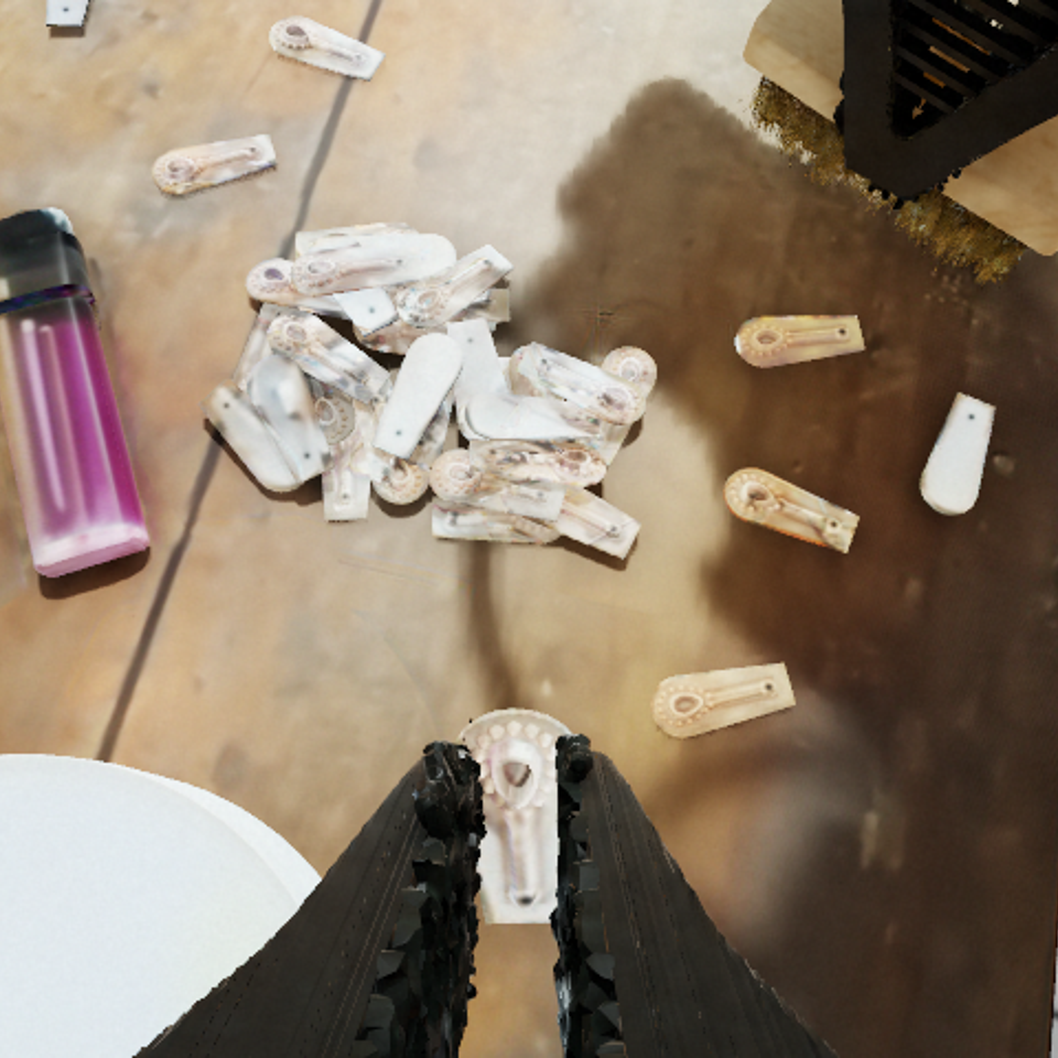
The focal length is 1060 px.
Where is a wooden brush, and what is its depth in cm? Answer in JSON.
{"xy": [1048, 186], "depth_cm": 20.1}
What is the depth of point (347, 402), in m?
0.22
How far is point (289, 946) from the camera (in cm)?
6.2
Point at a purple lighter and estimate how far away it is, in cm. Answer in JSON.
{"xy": [76, 439], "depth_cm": 21.3}
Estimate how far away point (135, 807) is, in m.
0.16
